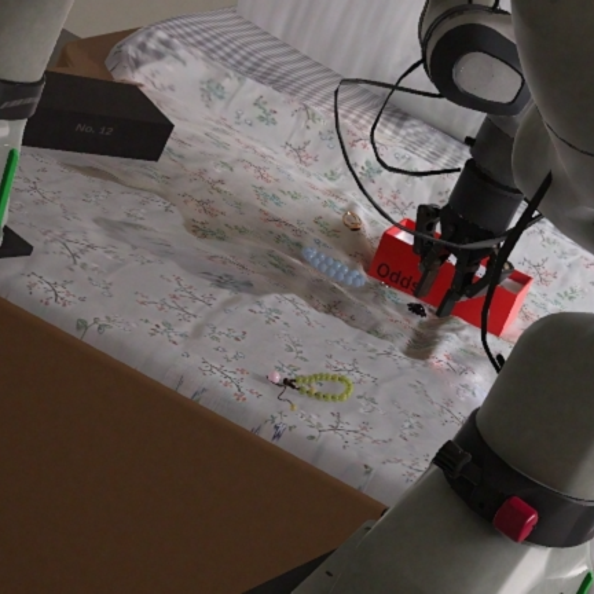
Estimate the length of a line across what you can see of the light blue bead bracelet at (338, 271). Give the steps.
Real size ≈ 7.9 cm
Edges: (302, 252), (362, 284)
Size in the image = √((362 - 302)² + (284 - 252)²) = 68 px
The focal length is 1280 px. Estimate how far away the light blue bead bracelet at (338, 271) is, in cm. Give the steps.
Distance = focal length · real size / size in the image = 1280 · 7.9 / 68 = 148.7 cm
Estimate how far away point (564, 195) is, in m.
0.78
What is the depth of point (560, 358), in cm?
83.0
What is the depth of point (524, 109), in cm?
134.9
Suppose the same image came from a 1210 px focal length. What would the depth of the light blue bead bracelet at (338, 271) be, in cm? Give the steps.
Distance = focal length · real size / size in the image = 1210 · 7.9 / 68 = 140.6 cm
